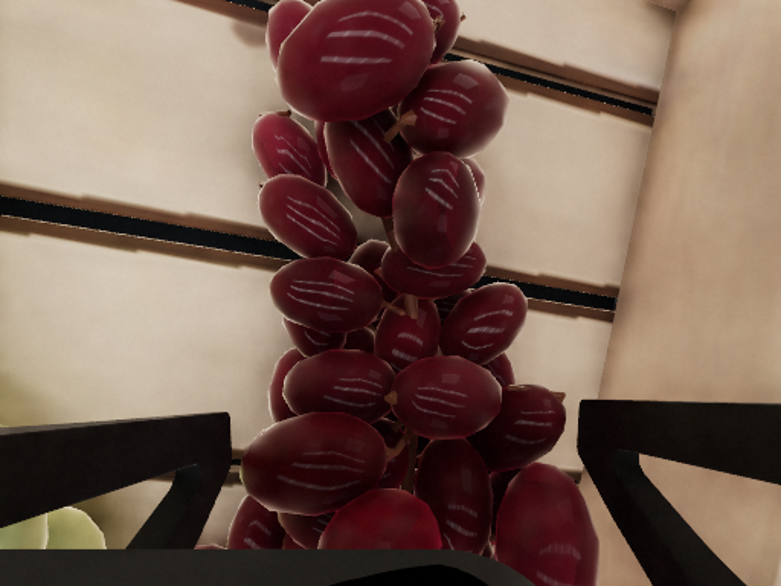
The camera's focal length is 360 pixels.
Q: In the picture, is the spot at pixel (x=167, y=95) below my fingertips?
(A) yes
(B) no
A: B
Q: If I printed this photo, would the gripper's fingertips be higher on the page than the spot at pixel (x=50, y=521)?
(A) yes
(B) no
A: A
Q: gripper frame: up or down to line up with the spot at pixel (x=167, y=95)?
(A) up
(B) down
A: A
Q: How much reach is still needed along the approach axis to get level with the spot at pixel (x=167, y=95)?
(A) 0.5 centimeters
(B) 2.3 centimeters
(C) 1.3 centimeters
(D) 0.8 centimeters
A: B
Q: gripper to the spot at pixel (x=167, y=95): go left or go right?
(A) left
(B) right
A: A
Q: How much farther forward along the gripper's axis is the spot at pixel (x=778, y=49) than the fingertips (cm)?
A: 1.3 centimeters.
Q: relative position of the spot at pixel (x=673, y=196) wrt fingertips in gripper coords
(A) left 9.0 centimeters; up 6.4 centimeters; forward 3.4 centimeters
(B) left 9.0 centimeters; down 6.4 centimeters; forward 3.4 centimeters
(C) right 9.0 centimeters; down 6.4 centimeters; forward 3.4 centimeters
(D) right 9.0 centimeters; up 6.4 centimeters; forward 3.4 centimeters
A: D
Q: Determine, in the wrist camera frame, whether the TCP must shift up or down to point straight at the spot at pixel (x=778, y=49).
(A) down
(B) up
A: B
